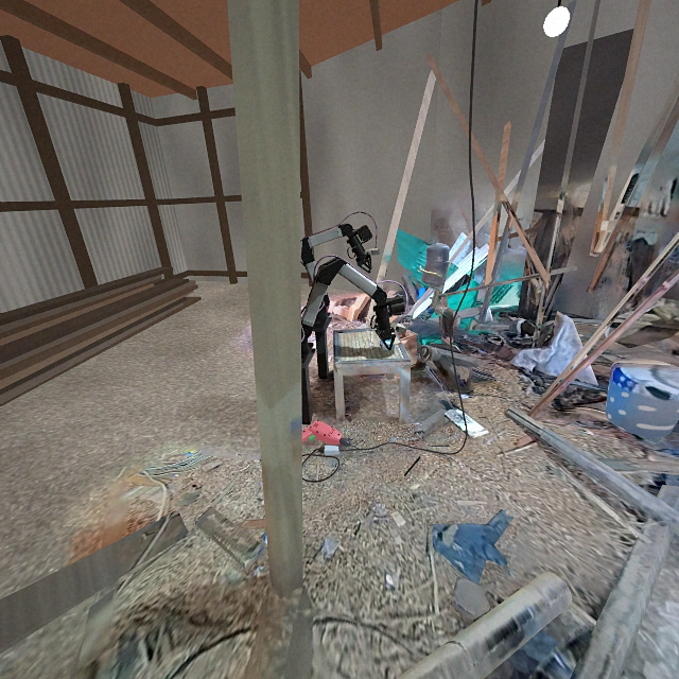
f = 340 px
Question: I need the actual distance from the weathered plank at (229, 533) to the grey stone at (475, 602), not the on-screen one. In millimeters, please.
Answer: around 727 mm

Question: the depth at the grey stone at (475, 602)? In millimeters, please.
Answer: around 886 mm

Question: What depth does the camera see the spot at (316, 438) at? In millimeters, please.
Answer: around 1537 mm

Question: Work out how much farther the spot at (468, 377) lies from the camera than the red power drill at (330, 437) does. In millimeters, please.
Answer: around 301 mm

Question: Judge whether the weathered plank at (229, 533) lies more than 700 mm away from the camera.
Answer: yes

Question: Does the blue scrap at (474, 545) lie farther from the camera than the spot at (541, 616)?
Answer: yes

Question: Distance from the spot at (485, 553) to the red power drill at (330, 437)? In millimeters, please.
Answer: around 699 mm

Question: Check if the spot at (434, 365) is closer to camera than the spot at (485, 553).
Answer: no

